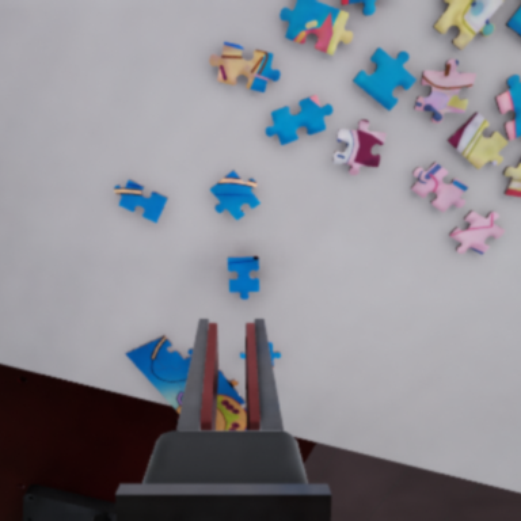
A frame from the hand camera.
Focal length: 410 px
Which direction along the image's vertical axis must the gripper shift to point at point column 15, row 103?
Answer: up
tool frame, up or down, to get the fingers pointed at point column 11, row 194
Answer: up
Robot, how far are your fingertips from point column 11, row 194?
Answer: 138 mm
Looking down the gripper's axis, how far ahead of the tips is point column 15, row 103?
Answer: 79 mm
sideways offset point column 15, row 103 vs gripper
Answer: left 96 mm
